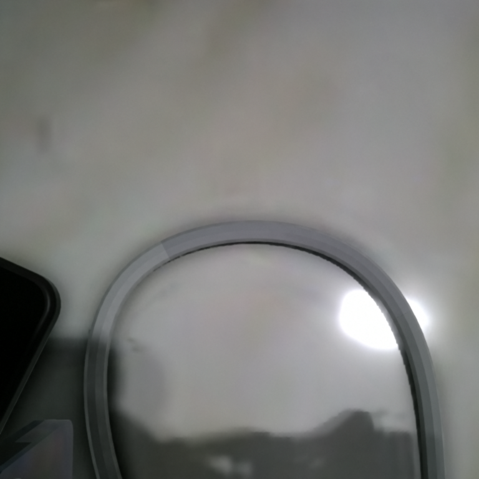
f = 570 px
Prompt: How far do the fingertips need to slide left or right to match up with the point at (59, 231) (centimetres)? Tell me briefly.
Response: About 6 cm left, I think.

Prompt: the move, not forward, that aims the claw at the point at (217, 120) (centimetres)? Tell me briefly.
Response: 2 cm left and 9 cm up to line up with the point at (217, 120).

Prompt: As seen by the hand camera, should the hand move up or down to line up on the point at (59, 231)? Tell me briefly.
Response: Nudge it up.

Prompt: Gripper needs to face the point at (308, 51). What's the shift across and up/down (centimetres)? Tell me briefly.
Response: 2 cm right and 12 cm up, roughly.

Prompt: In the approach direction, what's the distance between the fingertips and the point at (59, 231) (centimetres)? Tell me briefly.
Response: Something like 4 cm.

